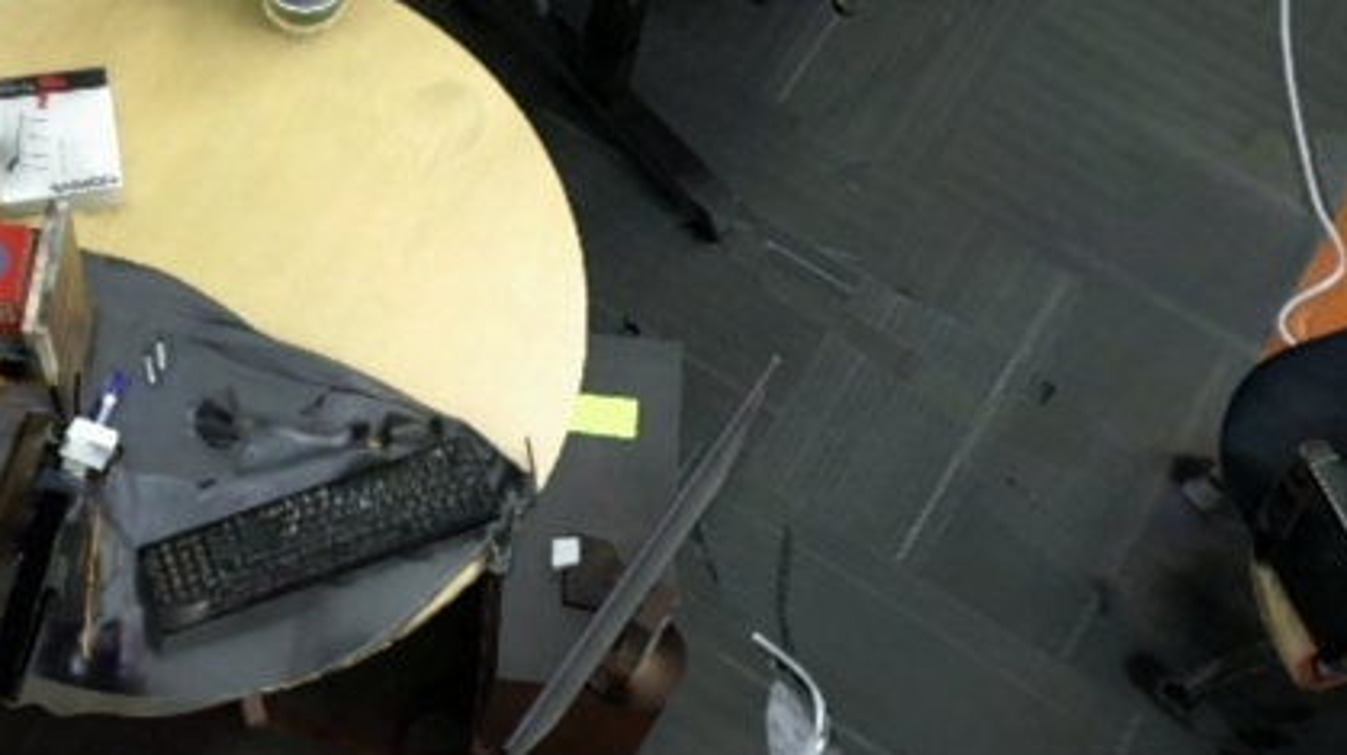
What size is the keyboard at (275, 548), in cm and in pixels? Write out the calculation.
Physical size ≈ 43.9 cm
Edges: (148, 592), (488, 475)
Size in pixels = √((488 − 148)² + (592 − 475)²) = 360 px
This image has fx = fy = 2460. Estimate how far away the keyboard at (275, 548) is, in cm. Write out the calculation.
Distance = focal length × physical size / size in pixels = 2460 × 43.9 / 360 = 300.0 cm
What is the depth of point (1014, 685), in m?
3.725
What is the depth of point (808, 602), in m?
3.778
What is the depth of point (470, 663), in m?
3.730
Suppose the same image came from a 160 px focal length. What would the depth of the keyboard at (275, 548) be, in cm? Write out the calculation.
Distance = focal length × physical size / size in pixels = 160 × 43.9 / 360 = 19.5 cm
